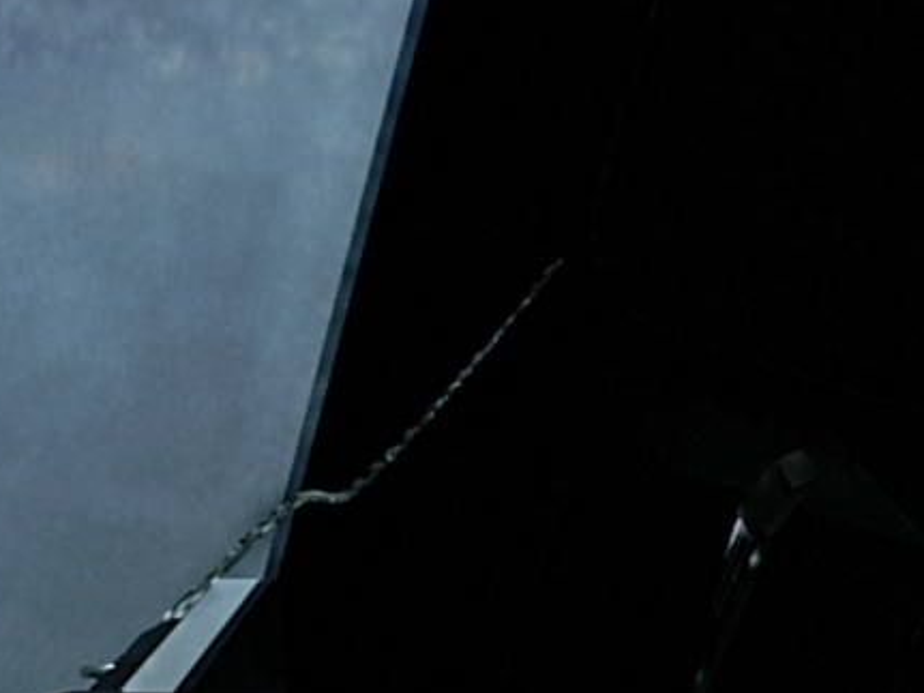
the twisted cord at (266,526) side relative to gripper (left/right): left
the twisted cord at (266,526) depth (from camera) (mm): 426
Wrist camera up/down from the gripper's centerline toward the point at (356,26): up
the point at (356,26) side-to-side offset from the jaws (mm; positive means right): -76
the point at (356,26) z-depth (mm): 404
